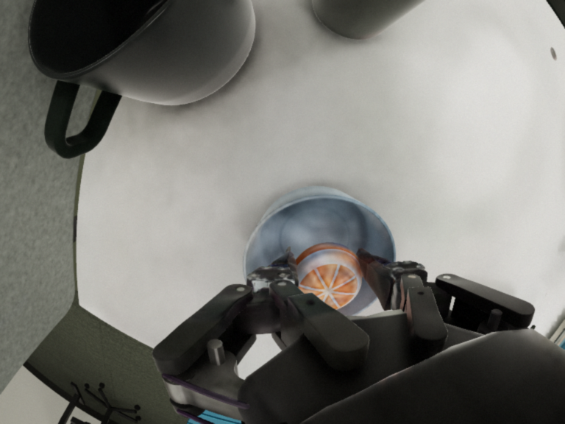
Query: Where along the depth axis is the spot at [134, 6], counting from the camera?
Result: 12.8 cm
Query: What's the extra depth of the spot at [304, 29] beyond the spot at [232, 345]?
Result: 7.3 cm
Query: Need depth of the black mug at pixel [190, 33] from the camera.
Result: 8.1 cm
Query: Is it more than 9 cm from the camera to the spot at [100, 211]?
Result: yes
Query: So how far away from us is the spot at [201, 347] in this picture?
Result: 6.3 cm
Query: Are the camera and the spot at [192, 201] separated by more than 50 cm?
Result: no
Query: Roughly how far is the black mug at pixel [190, 33] from the spot at [100, 211] in the actual scene?
Result: 21.9 cm
